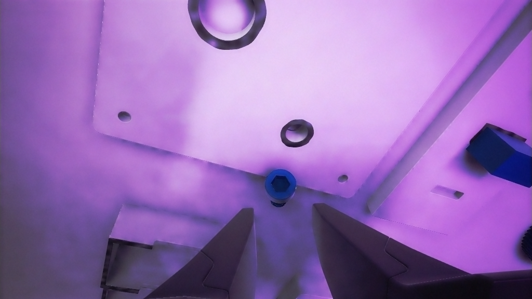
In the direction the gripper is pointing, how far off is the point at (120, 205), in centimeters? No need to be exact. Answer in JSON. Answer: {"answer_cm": 4}
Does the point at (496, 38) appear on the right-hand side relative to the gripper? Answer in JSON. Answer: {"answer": true}
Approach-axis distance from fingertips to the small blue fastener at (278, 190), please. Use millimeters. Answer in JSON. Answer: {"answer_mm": 15}
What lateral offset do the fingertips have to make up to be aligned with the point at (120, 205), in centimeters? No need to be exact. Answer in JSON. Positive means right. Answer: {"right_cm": -7}
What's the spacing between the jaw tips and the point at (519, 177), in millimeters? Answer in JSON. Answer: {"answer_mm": 91}
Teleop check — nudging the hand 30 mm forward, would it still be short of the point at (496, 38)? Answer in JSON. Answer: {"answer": false}
